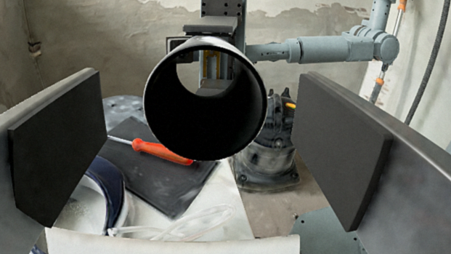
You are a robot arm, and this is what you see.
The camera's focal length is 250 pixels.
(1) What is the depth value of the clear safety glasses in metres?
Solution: Close to 0.319 meters.
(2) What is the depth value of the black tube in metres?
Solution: Close to 0.139 meters.
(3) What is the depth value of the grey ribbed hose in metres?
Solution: Close to 0.905 meters.
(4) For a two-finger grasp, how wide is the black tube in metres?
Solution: Probably around 0.050 meters.
